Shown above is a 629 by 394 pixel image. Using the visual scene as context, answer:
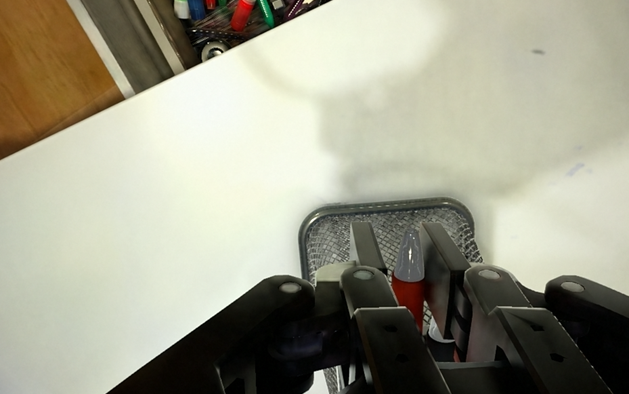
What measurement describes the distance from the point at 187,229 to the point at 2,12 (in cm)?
88.6

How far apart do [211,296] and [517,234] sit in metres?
0.182

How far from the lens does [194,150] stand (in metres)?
0.265

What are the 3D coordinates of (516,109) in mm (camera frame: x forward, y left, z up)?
(263, -107, 46)

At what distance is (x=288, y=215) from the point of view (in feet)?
0.914

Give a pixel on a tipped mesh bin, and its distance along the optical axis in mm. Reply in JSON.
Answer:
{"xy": [338, 211], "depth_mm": 271}

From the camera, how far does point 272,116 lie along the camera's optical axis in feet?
0.855

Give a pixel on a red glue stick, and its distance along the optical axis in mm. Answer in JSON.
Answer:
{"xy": [240, 23], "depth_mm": 554}

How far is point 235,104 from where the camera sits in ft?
0.847

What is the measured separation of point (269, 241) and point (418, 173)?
0.092 metres

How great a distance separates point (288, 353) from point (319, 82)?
0.167 meters

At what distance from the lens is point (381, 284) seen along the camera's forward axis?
0.119 m

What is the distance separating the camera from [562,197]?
0.917 ft

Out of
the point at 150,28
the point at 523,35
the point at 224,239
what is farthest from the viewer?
the point at 150,28

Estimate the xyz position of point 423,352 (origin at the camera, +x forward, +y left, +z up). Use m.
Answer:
(0.087, -0.019, -0.027)

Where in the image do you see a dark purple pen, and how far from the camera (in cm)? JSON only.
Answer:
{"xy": [295, 5], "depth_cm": 54.3}

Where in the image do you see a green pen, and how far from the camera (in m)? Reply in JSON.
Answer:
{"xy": [267, 13], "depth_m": 0.539}

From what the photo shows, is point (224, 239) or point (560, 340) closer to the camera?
point (560, 340)

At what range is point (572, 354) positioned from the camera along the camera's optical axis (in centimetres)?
8.7

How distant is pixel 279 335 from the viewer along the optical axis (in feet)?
0.378

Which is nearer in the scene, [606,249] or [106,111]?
[106,111]
